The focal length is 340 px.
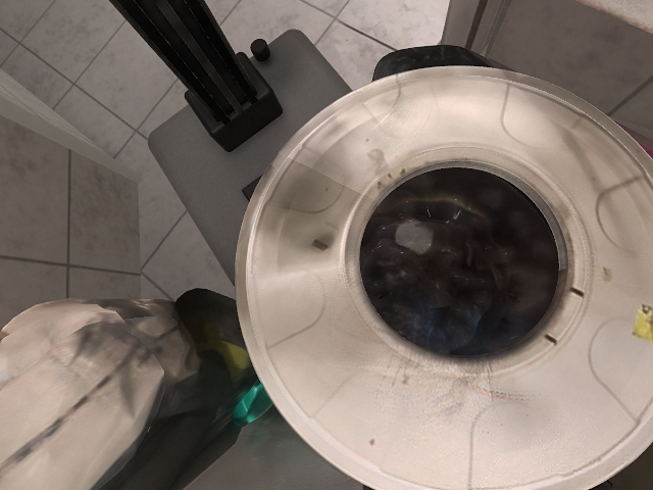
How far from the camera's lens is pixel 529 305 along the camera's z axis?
44.1 centimetres

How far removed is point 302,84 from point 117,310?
590 millimetres

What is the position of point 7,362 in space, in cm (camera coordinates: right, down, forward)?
(-42.0, 15.5, 44.7)

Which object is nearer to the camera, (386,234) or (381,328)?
(381,328)

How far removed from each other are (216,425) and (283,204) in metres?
0.389

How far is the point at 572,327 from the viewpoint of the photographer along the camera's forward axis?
0.891 feet

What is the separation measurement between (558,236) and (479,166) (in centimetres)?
8.8

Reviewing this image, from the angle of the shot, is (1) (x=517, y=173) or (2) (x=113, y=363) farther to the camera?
(2) (x=113, y=363)

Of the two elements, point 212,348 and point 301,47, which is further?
point 301,47

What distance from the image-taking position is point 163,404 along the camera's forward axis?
1.510 ft

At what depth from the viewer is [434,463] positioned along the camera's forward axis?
11.73 inches

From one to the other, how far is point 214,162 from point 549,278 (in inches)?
26.46

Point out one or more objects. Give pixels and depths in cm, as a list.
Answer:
- white round bin lid (439, 419): 28.7 cm

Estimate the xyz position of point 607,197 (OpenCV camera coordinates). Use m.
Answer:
(0.247, -0.042, 0.298)

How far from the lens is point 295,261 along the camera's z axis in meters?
0.334

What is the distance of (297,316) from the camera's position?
32.7cm

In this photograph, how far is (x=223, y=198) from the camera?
749 mm

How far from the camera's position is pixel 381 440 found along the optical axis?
1.001ft
